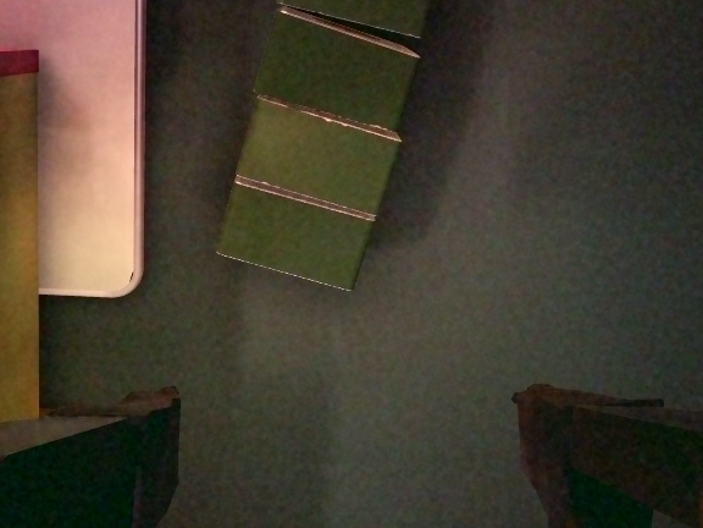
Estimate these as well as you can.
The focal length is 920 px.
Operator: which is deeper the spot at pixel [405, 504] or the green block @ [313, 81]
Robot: the spot at pixel [405, 504]
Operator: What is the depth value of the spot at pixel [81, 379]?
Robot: 284 mm
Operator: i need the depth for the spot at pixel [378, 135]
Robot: 230 mm
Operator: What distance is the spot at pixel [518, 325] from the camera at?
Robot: 285 mm
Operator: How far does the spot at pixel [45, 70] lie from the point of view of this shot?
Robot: 253 mm
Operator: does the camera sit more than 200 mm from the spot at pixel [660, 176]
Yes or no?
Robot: yes
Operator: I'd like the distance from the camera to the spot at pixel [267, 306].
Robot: 280 mm
